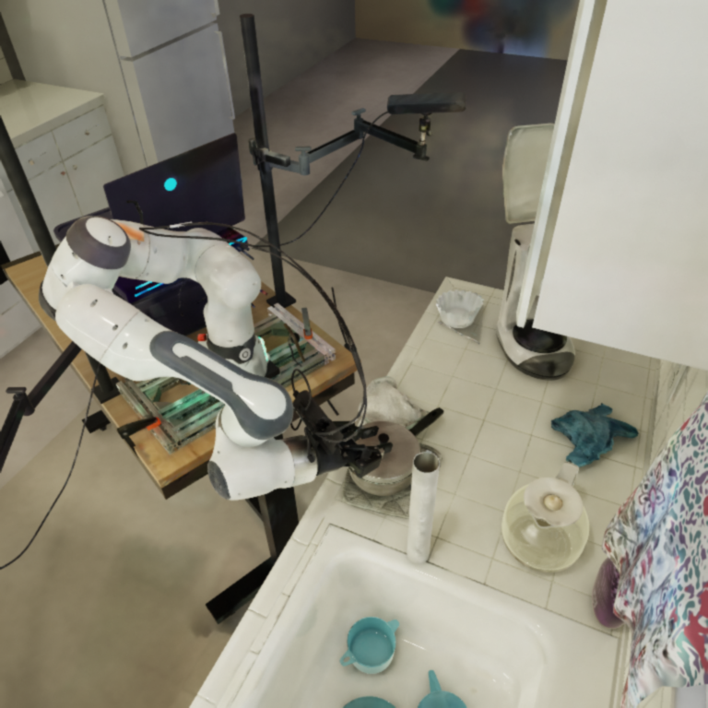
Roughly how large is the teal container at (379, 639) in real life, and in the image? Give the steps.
Real size ≈ 10.0 cm
Edge pixels: (347, 636), (394, 650)
Apparent size = √((394 − 347)² + (650 − 636)²) = 49 px
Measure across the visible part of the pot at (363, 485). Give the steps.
Real size ≈ 11.5 cm
Edge pixels: (354, 480), (409, 485)
Apparent size = √((409 − 354)² + (485 − 480)²) = 55 px
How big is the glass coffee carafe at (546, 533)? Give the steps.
Real size ≈ 16.9 cm
Edge pixels: (536, 479), (554, 572)
Apparent size = √((554 − 536)² + (572 − 479)²) = 95 px
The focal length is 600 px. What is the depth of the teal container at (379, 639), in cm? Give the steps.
Depth = focal length × real size ÷ apparent size = 600 × 10.0 ÷ 49 = 122.4 cm
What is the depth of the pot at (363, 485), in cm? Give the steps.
Depth = focal length × real size ÷ apparent size = 600 × 11.5 ÷ 55 = 125.5 cm
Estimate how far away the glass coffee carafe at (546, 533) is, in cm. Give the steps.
Depth = focal length × real size ÷ apparent size = 600 × 16.9 ÷ 95 = 106.7 cm
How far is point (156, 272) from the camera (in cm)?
119.8
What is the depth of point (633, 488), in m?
1.269
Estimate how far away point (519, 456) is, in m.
1.335
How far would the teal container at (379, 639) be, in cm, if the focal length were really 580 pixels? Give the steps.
Depth = focal length × real size ÷ apparent size = 580 × 10.0 ÷ 49 = 118.4 cm
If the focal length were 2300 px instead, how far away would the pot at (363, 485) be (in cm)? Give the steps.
Depth = focal length × real size ÷ apparent size = 2300 × 11.5 ÷ 55 = 480.9 cm
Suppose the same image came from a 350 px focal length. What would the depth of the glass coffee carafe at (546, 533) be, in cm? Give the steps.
Depth = focal length × real size ÷ apparent size = 350 × 16.9 ÷ 95 = 62.3 cm
